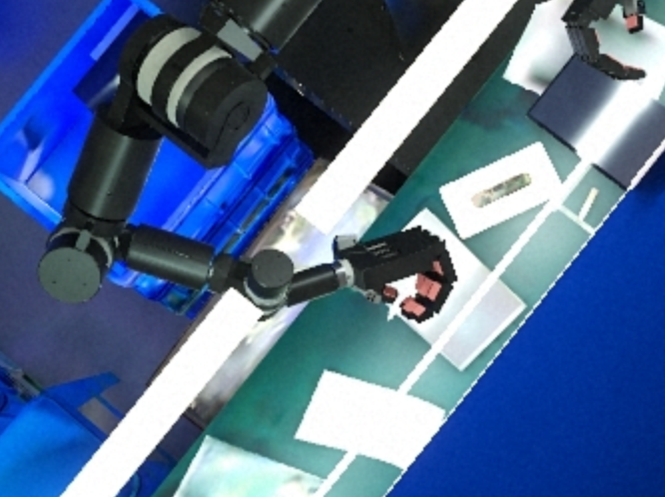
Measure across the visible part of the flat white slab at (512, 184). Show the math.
True size ~ 19.7 cm
Opposite edges: (451, 213), (552, 166)
Apparent size = sqrt((552 - 451)**2 + (213 - 166)**2) = 111 px
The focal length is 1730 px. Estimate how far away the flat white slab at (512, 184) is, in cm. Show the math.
Distance = focal length * true size / apparent size = 1730 * 19.7 / 111 = 307.0 cm
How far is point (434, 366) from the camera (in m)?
3.03
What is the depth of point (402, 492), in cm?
261.9
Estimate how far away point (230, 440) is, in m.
3.04
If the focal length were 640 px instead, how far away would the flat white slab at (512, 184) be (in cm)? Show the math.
Distance = focal length * true size / apparent size = 640 * 19.7 / 111 = 113.6 cm
